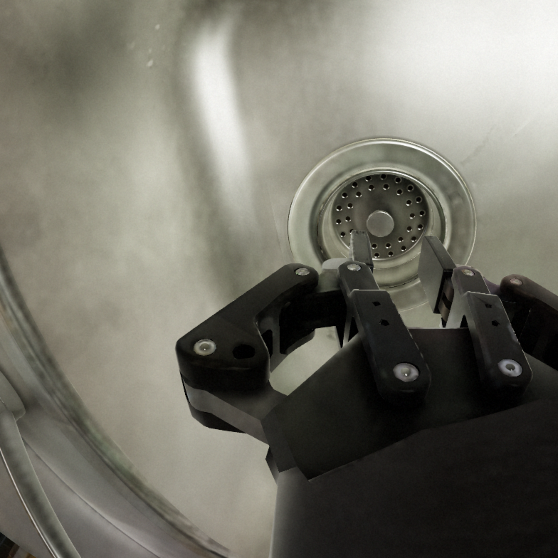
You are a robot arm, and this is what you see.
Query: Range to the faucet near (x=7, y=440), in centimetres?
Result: 11.8 cm
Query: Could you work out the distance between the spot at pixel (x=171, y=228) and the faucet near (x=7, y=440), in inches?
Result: 5.5 in
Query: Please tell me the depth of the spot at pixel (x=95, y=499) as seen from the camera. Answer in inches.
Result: 7.7 in
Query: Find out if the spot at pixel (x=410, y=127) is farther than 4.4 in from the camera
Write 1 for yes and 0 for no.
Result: 1
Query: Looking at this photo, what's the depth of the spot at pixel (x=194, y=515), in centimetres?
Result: 16.9 cm
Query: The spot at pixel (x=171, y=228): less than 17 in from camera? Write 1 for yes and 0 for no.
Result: 1
